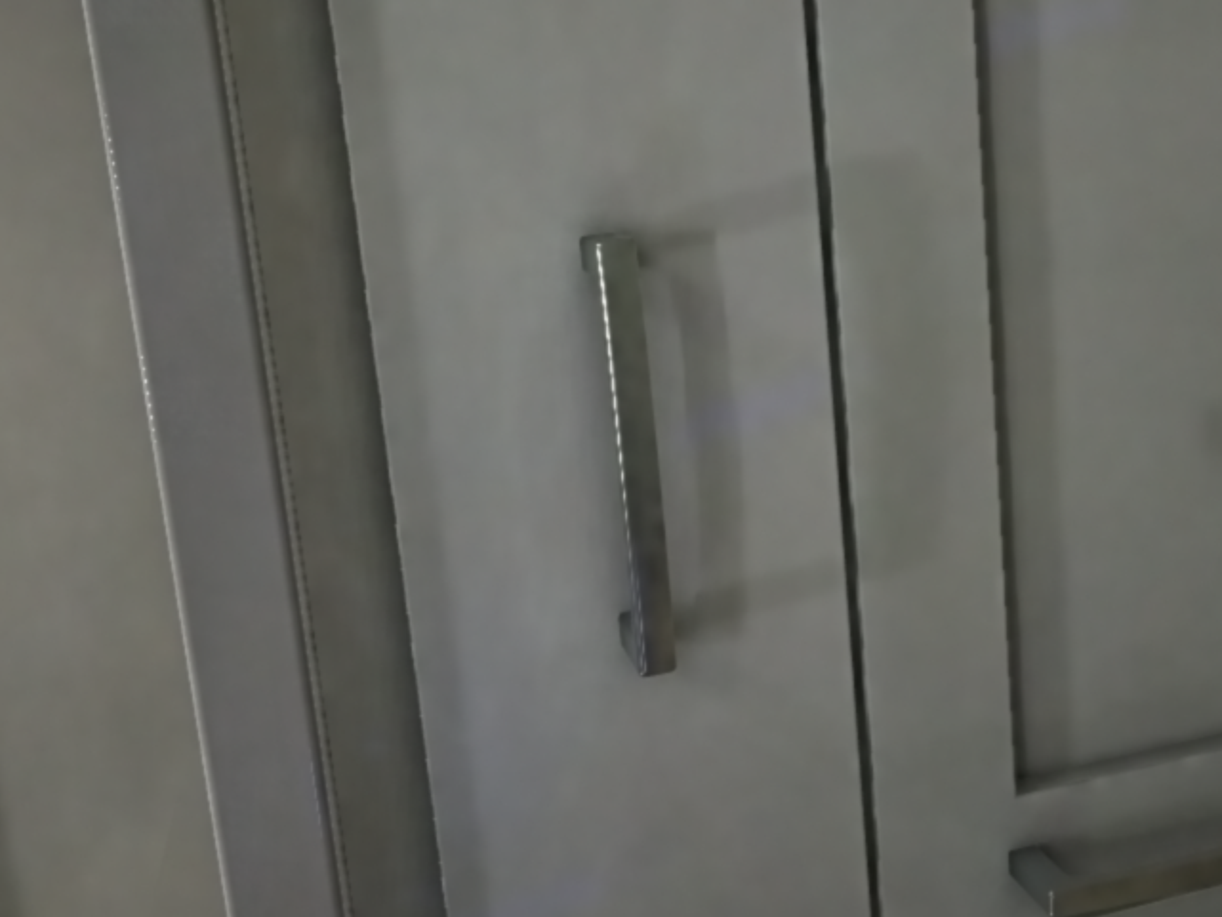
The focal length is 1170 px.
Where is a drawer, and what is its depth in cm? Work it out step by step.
Location: (616, 0)
Edge pixels: (379, 390), (829, 357)
Apparent span = sqrt((829 - 379)^2 + (390 - 357)^2) = 451 px
Physical span ≈ 16.3 cm
Depth = focal length * physical span / apparent span = 1170 * 16.3 / 451 = 42.3 cm
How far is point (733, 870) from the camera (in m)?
0.45
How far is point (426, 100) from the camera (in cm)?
39.0
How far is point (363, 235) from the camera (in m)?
0.39
